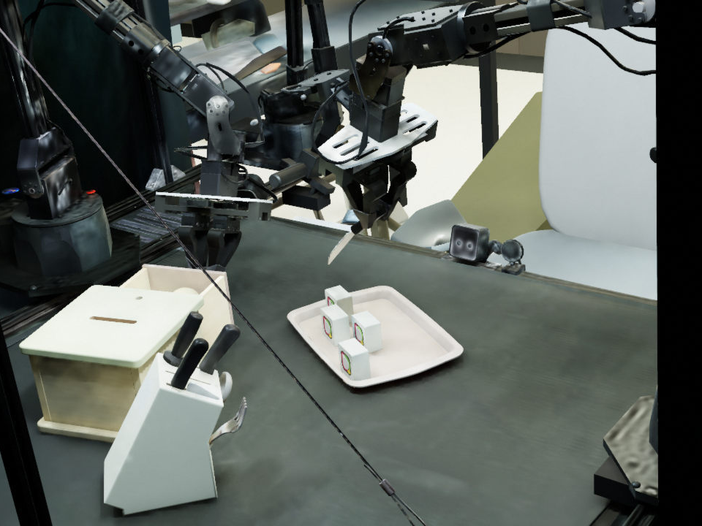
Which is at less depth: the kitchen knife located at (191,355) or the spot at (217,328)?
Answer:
The kitchen knife located at (191,355).
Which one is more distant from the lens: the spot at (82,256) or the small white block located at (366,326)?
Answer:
The spot at (82,256).
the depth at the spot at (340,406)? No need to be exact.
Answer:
~1.2 m.
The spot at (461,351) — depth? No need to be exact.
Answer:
~1.3 m.
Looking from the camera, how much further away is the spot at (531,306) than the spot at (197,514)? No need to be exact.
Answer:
~0.3 m.
